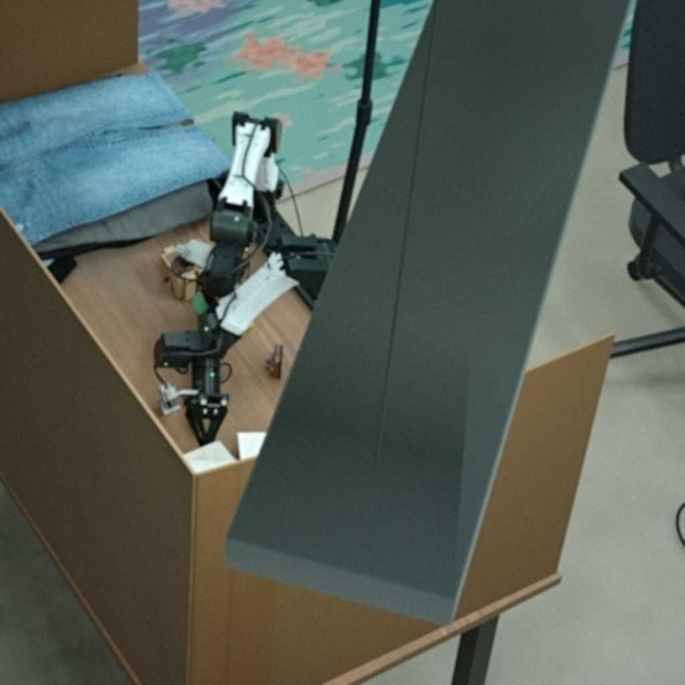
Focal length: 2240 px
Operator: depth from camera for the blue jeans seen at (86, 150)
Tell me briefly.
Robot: Approximately 4.84 metres.
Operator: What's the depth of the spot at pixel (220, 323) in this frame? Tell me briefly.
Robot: 4.26 metres from the camera.
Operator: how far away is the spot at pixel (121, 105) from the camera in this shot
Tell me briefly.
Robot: Approximately 4.97 metres.
